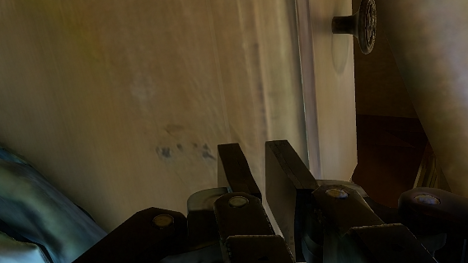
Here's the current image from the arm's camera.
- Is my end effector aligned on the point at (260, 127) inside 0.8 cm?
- no
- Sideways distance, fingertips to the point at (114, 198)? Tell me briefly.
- 5 cm to the left.
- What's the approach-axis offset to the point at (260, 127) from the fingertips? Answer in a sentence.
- It's 6 cm.
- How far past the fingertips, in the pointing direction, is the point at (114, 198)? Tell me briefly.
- Around 12 cm to go.
